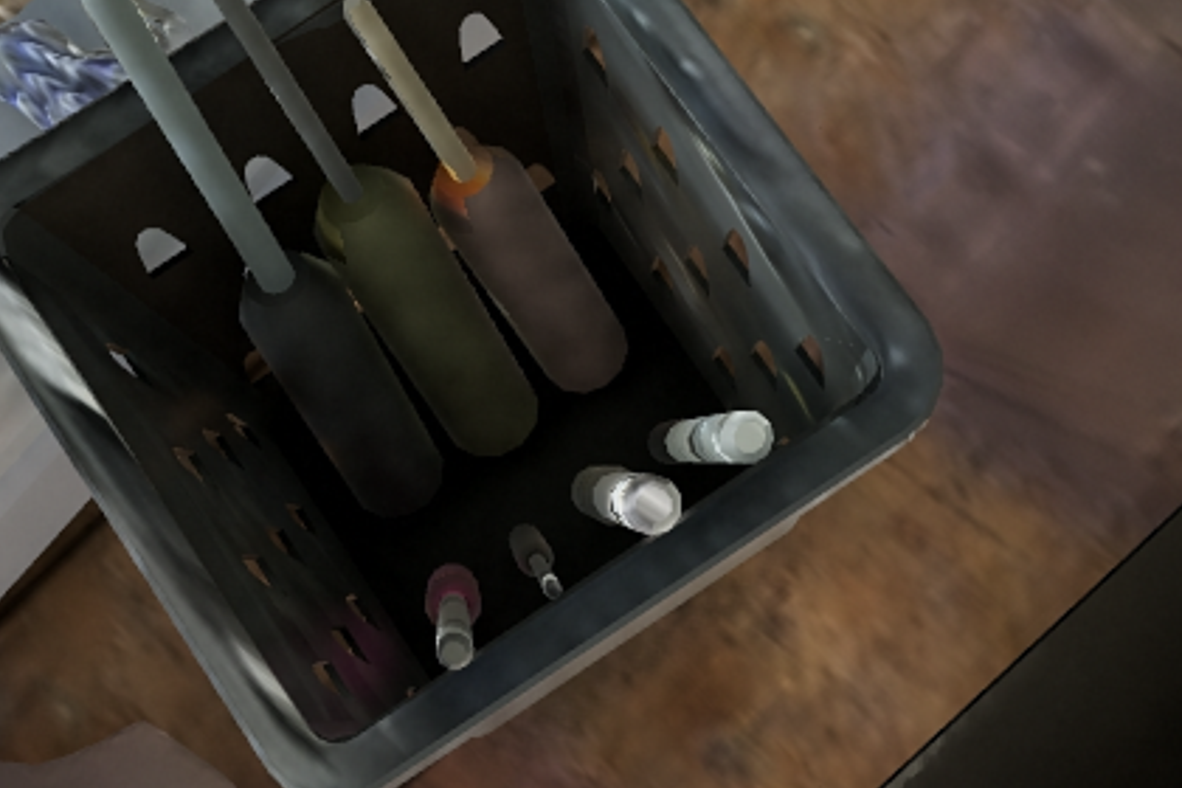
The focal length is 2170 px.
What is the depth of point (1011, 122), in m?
0.412
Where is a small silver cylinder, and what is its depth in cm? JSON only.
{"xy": [671, 446], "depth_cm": 35.8}
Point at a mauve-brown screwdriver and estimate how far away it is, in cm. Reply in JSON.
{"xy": [507, 246], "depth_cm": 35.4}
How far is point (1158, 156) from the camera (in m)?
0.408
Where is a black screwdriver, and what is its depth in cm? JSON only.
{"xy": [378, 429], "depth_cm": 37.2}
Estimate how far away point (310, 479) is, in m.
0.409
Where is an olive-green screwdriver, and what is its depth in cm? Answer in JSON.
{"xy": [454, 336], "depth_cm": 36.3}
